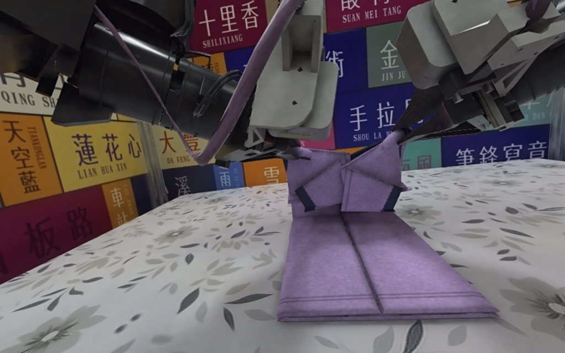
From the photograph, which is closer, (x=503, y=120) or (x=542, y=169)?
(x=503, y=120)

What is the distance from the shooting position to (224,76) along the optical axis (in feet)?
0.477

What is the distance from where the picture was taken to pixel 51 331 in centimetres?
22.1

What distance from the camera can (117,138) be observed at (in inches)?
26.53

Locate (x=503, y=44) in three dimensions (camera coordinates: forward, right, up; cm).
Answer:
(10.1, 9.5, 5.7)

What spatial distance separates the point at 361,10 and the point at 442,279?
71.9 centimetres

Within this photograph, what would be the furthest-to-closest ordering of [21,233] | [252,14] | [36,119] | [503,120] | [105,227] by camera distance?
[252,14] → [105,227] → [36,119] → [21,233] → [503,120]

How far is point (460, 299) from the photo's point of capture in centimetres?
18.5

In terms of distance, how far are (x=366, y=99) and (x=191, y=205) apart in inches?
23.47

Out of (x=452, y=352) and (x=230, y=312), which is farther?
(x=230, y=312)

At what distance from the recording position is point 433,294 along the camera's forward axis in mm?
194

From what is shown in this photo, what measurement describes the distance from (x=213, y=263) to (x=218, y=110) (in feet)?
0.699

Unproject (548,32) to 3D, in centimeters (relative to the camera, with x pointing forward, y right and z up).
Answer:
(9.1, 10.3, 5.6)

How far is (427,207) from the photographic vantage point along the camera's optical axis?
410 mm

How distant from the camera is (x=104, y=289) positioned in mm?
280

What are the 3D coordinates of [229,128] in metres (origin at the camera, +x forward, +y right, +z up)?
(0.104, -0.024, 0.021)

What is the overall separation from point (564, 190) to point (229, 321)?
591 millimetres

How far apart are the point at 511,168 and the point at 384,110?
352 millimetres

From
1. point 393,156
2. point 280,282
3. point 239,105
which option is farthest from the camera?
point 393,156

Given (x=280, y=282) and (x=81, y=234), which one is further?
(x=81, y=234)

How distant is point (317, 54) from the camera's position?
0.122 metres

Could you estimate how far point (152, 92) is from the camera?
16.0 centimetres

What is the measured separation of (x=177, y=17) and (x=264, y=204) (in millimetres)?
423
